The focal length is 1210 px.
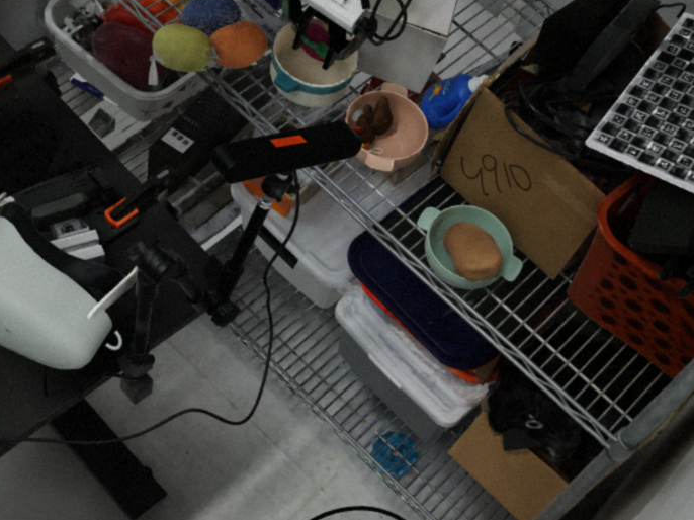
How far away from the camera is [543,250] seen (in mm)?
1660

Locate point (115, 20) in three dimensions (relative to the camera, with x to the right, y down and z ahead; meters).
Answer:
(-0.428, -0.443, 2.245)

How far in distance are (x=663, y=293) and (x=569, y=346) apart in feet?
1.776

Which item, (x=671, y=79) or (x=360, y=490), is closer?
(x=671, y=79)

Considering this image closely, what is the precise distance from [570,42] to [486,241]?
280mm

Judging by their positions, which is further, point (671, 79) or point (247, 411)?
point (247, 411)

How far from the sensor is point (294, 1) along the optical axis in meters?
1.664

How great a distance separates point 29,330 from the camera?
4.255 ft

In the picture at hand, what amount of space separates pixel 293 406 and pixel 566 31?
1.030 metres

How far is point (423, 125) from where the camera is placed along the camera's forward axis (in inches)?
67.90

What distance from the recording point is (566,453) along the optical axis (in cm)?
192.5

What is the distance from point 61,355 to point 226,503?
955 mm

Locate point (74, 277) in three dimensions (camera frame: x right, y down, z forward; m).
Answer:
(-0.299, 0.019, 1.330)

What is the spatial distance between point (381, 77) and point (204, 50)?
10.68 inches

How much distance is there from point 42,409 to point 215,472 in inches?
33.25

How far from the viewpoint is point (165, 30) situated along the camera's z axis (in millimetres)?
1708

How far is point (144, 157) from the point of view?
254.1cm

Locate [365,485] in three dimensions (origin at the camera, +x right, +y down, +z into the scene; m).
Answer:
(0.035, 0.422, 2.269)

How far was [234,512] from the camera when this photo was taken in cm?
219.5

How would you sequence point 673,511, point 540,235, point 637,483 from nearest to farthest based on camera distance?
point 673,511
point 540,235
point 637,483

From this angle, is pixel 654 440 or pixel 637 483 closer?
pixel 637 483

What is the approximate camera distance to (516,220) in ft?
5.446

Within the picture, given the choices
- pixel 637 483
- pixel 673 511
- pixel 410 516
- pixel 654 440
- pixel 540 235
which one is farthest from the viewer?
pixel 654 440
